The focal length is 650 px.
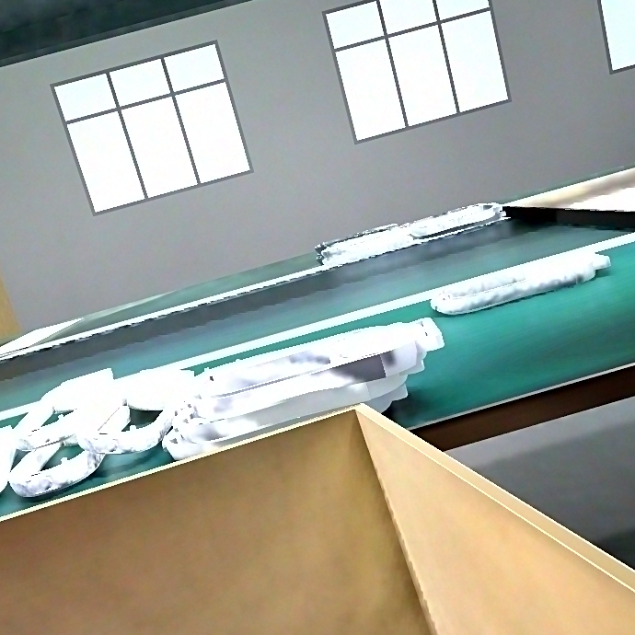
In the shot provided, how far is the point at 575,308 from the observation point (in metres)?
0.544

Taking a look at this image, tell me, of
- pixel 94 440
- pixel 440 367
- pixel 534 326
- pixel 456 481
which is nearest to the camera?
pixel 456 481

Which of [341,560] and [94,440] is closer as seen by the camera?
[341,560]

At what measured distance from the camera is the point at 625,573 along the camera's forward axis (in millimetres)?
170

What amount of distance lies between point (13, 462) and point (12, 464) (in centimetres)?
2.1

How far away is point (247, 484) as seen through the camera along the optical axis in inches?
12.91

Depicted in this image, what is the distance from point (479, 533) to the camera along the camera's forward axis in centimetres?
23.6

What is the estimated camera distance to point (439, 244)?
112.6 cm

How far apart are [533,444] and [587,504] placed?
14.20 inches

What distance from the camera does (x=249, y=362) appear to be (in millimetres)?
538

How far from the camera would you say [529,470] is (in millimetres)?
1739

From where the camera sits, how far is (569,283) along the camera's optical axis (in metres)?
0.615

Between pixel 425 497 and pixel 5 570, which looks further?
pixel 5 570

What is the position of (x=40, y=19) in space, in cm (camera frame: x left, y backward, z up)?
(43.2, -100.5, 46.5)

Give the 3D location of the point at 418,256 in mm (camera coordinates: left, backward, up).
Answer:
(-164, -1058, 99)

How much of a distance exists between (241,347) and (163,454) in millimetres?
278

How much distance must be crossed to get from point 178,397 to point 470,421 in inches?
10.07

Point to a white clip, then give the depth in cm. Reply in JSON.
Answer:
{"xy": [367, 350], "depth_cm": 45.3}
